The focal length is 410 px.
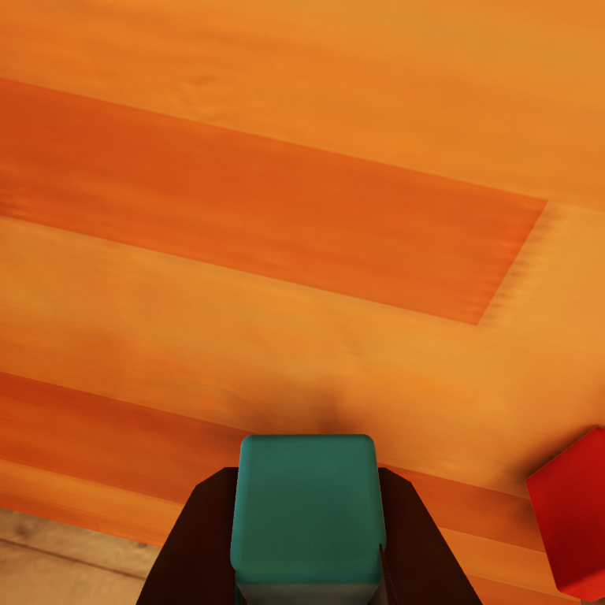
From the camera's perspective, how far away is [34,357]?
0.407ft

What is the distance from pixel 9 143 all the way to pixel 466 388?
117 millimetres

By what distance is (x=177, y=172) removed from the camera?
0.267 ft

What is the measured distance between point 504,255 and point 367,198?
1.17 inches

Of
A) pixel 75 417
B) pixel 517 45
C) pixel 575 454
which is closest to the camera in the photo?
pixel 517 45

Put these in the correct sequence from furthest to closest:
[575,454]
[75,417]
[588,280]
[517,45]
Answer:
1. [75,417]
2. [575,454]
3. [588,280]
4. [517,45]

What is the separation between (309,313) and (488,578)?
14.5 cm

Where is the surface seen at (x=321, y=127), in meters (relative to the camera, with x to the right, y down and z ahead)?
(0.003, -0.031, 0.072)

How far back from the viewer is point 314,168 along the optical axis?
0.076 m

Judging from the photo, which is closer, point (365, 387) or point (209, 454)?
point (365, 387)

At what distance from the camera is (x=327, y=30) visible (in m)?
0.063

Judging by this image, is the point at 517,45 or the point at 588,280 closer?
the point at 517,45

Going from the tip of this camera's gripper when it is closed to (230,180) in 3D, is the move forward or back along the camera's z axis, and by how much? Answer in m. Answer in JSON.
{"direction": "back", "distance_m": 0.020}

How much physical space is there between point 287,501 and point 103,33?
9.0 cm

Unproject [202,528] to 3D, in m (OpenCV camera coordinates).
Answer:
(-0.020, 0.044, 0.080)

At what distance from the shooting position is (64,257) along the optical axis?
99 millimetres

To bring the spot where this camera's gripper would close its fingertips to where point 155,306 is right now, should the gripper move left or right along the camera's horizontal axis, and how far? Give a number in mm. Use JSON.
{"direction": "left", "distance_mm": 39}

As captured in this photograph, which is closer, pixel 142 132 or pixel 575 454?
pixel 142 132

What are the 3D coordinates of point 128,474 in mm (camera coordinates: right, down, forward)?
(-68, 67, 159)

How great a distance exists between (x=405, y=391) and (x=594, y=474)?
0.048m

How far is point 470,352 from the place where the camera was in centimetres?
9.7

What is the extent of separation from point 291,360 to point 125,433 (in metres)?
0.074

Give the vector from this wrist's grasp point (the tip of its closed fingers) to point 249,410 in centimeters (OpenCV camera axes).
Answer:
(-1.7, -1.6, 2.2)

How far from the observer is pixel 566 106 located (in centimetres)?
6.4

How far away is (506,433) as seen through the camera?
111mm

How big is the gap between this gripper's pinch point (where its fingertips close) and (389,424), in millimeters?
32

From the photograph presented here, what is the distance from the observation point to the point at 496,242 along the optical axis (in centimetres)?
7.9
